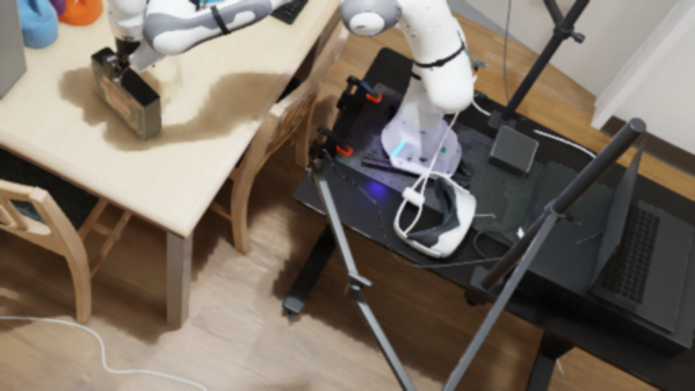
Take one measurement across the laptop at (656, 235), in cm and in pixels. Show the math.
Real span ≈ 23.7 cm
Endpoints: (605, 221), (689, 244)
Span in pixels = √((689 − 605)² + (244 − 221)²) = 87 px
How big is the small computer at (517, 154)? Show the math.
Real span ≈ 12.1 cm
Endpoints: (492, 142), (532, 161)
Span in pixels = √((532 − 492)² + (161 − 142)²) = 44 px
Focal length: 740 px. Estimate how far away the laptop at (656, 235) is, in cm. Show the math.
Depth = focal length × real span ÷ span in pixels = 740 × 23.7 ÷ 87 = 201.6 cm
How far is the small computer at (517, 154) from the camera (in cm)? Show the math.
Depth = focal length × real span ÷ span in pixels = 740 × 12.1 ÷ 44 = 203.5 cm
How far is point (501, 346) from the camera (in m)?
2.643
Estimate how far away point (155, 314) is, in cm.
244.7
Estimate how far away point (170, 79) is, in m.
1.966
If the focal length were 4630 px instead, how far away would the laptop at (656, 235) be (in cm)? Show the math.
Depth = focal length × real span ÷ span in pixels = 4630 × 23.7 ÷ 87 = 1261.3 cm
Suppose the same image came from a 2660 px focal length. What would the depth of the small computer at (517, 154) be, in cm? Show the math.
Depth = focal length × real span ÷ span in pixels = 2660 × 12.1 ÷ 44 = 731.5 cm
